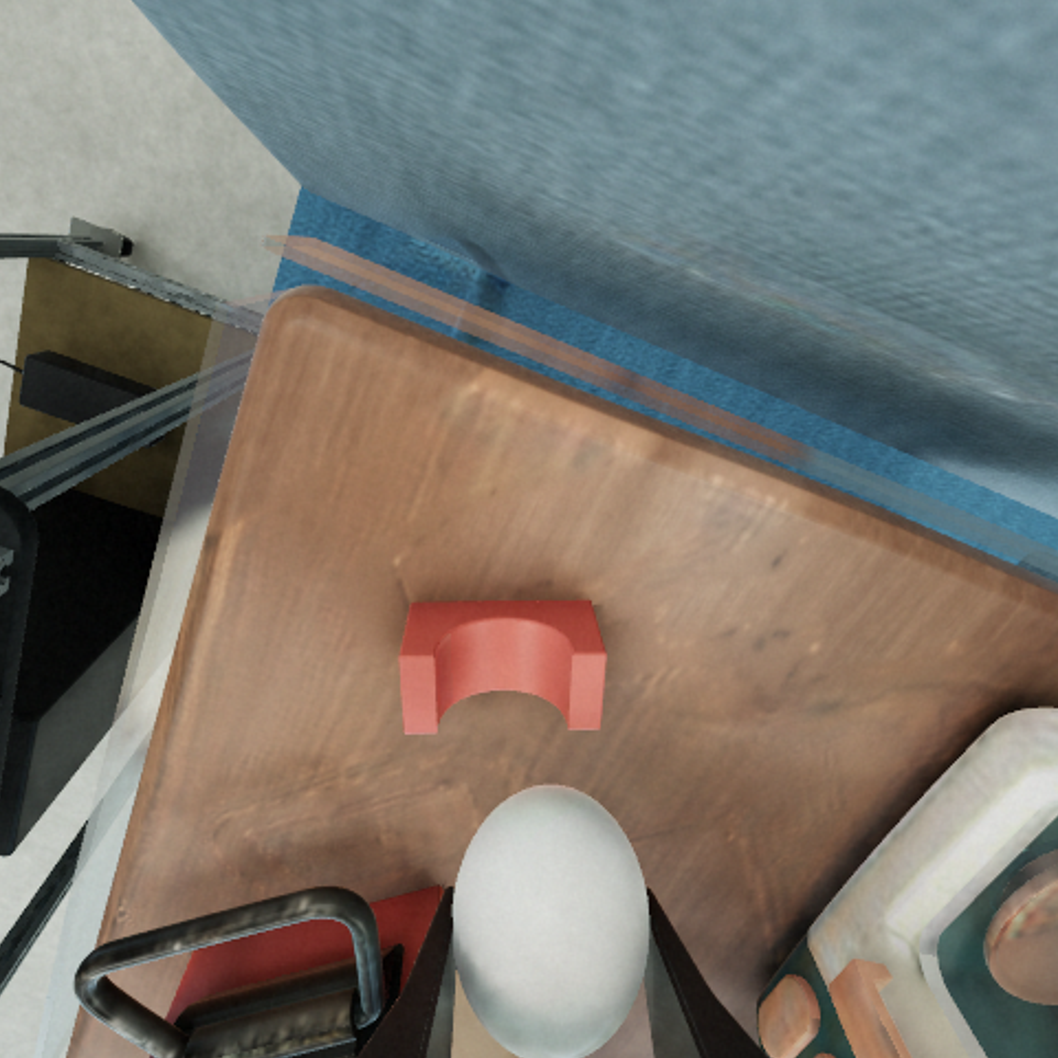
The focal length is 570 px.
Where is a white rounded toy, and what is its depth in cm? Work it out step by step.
Pixel: (577, 905)
Endpoints: (453, 924), (648, 924)
Apparent size = 648 - 453 = 195 px
True size ~ 3.9 cm
Depth = focal length * true size / apparent size = 570 * 3.9 / 195 = 11.4 cm
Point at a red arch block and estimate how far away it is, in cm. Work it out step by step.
Pixel: (526, 632)
Endpoints: (400, 668), (604, 663)
Apparent size = sqrt((604 - 400)**2 + (668 - 663)**2) = 204 px
True size ~ 5.9 cm
Depth = focal length * true size / apparent size = 570 * 5.9 / 204 = 16.5 cm
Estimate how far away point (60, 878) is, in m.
0.510
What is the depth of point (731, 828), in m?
0.232
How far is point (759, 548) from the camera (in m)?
0.188
